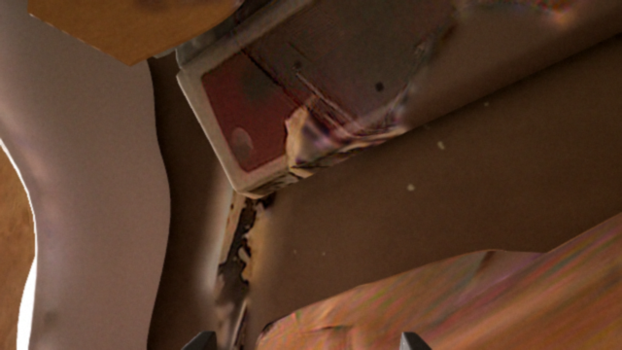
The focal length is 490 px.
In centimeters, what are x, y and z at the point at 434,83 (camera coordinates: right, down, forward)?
(7.4, -5.5, 29.2)

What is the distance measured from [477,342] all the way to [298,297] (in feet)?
0.58

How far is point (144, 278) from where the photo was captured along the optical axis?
0.38 metres

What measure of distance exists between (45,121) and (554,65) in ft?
1.09

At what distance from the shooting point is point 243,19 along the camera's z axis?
1.127 feet

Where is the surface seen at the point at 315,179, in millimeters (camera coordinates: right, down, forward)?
(3, 3, 364)

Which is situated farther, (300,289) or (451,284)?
(300,289)

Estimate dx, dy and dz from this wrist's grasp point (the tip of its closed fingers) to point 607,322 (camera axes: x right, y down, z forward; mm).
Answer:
(107, 13, 66)

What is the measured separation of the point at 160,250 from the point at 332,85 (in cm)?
20.8

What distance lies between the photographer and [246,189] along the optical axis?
1.190ft

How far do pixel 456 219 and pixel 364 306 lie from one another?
0.12 meters

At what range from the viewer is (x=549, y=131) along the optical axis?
0.28 m

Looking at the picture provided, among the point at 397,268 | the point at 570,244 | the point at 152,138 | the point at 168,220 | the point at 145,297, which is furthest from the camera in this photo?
the point at 152,138

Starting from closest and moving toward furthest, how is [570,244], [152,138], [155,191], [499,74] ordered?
1. [570,244]
2. [499,74]
3. [155,191]
4. [152,138]

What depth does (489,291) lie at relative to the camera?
0.19 m

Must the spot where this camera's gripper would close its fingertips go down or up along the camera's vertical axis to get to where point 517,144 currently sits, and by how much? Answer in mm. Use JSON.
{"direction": "up", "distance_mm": 58}

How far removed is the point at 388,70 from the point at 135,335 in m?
0.27

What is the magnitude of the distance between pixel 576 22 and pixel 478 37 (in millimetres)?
49

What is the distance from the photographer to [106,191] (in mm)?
351

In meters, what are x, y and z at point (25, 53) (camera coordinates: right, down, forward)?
(-0.207, -0.088, 0.356)

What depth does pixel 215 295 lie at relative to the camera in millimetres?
390

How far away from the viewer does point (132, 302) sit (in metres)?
0.37

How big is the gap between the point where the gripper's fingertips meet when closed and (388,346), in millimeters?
96

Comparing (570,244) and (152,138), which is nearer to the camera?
(570,244)

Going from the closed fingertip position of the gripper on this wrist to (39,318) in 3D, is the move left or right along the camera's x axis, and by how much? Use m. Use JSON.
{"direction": "left", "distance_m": 0.167}

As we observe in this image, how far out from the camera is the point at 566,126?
0.901 feet
